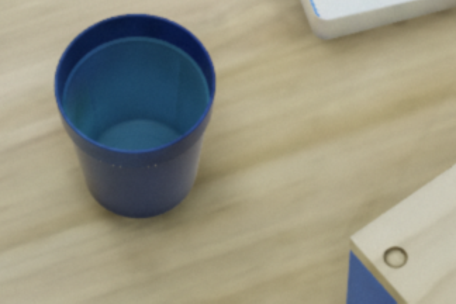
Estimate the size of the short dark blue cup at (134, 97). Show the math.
Physical size ≈ 10.1 cm
Edge pixels: (134, 14), (134, 218)
Apparent size = 218 − 14 = 204 px
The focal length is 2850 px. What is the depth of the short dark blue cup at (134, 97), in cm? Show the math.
Depth = focal length × physical size ÷ apparent size = 2850 × 10.1 ÷ 204 = 141.1 cm
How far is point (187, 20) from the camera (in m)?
1.432
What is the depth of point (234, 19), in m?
1.433
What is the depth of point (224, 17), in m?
1.433
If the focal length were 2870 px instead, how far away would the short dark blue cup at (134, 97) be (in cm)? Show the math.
Depth = focal length × physical size ÷ apparent size = 2870 × 10.1 ÷ 204 = 142.1 cm
